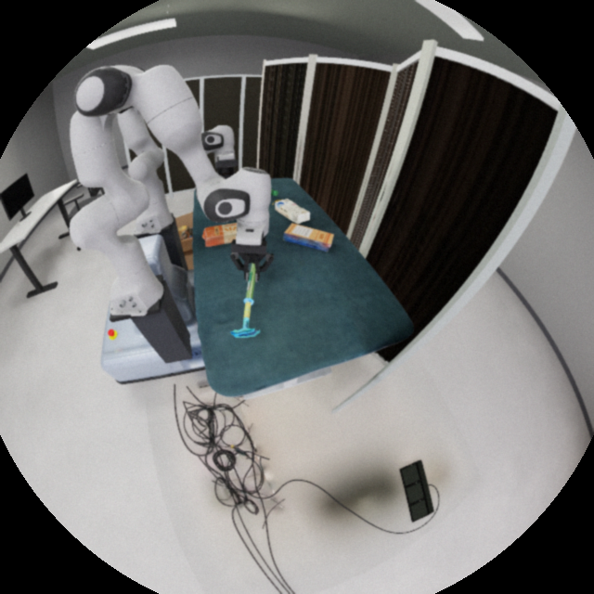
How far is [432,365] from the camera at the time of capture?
4.781ft

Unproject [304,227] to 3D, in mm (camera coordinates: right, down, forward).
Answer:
(36, -313, 988)

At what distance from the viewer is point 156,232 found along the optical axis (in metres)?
0.911

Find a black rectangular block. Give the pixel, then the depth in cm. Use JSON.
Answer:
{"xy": [420, 490], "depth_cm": 83.9}

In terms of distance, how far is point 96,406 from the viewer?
0.937 metres

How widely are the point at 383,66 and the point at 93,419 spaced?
106.78 inches

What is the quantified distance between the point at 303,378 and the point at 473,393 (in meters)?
1.410

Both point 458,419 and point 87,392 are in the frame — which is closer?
point 87,392

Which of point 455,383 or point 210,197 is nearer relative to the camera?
point 210,197

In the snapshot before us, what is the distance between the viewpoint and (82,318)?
4.289 ft

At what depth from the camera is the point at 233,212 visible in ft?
1.574

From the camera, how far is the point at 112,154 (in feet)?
1.039

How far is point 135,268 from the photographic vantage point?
1.782 feet

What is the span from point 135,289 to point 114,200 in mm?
283

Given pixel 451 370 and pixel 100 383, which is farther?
pixel 451 370

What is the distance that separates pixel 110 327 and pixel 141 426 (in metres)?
0.611

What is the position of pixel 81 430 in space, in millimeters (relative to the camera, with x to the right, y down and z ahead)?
(-1404, 867, 791)

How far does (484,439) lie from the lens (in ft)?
3.406
